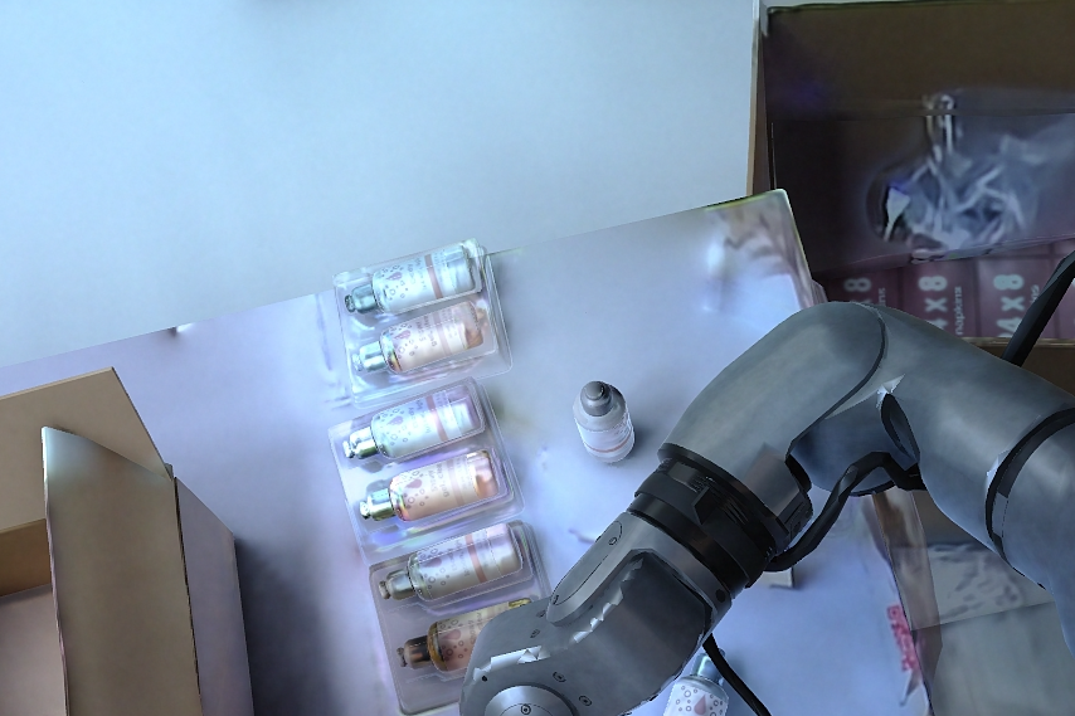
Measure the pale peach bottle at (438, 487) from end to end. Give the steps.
Actual size ≈ 6.0 cm
Endpoints: (391, 502), (495, 470)
Size in the image = √((495 − 391)² + (502 − 470)²) = 109 px
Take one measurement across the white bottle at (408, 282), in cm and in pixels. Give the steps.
Actual size ≈ 7.8 cm
Endpoints: (344, 300), (471, 266)
Size in the image = √((471 − 344)² + (300 − 266)²) = 131 px
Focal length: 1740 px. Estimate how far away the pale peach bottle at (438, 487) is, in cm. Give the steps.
Distance from the camera = focal length × actual size ÷ size in the image = 1740 × 6.0 ÷ 109 = 95.8 cm
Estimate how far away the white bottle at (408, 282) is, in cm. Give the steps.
Distance from the camera = focal length × actual size ÷ size in the image = 1740 × 7.8 ÷ 131 = 103.6 cm
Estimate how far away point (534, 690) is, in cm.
72.0
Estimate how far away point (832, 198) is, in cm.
151.6
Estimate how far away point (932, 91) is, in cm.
151.1
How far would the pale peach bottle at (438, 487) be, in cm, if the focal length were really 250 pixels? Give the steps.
Distance from the camera = focal length × actual size ÷ size in the image = 250 × 6.0 ÷ 109 = 13.8 cm
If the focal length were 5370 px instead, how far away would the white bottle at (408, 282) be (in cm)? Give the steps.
Distance from the camera = focal length × actual size ÷ size in the image = 5370 × 7.8 ÷ 131 = 319.7 cm
